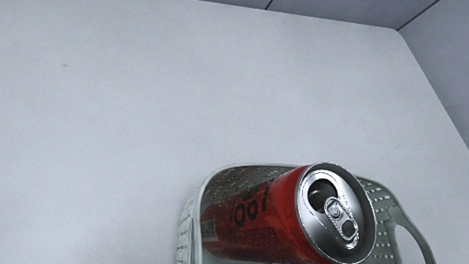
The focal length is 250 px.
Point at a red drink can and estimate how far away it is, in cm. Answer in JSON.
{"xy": [262, 228], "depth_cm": 14.6}
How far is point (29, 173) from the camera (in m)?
0.217
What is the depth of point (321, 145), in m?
0.361
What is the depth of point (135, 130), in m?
0.267
